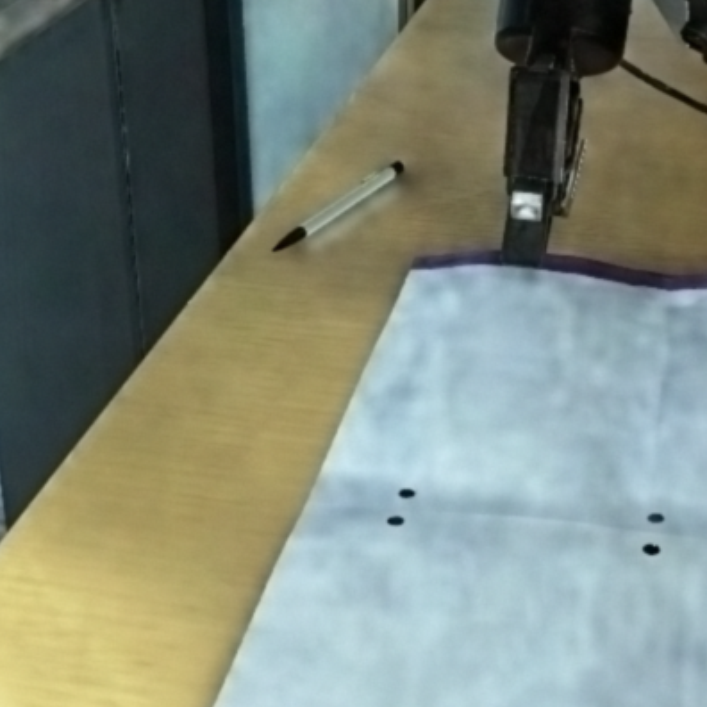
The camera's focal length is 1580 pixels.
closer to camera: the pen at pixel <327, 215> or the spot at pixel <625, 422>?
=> spot at pixel <625, 422>
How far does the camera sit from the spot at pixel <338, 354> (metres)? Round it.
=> 0.81
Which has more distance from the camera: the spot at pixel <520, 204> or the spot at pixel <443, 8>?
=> spot at pixel <443, 8>
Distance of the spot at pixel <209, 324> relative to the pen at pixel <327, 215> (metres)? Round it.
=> 0.14
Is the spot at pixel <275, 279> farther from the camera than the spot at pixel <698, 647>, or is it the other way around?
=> spot at pixel <275, 279>
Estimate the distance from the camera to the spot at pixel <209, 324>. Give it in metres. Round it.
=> 0.85
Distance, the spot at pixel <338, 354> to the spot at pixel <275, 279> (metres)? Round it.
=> 0.09
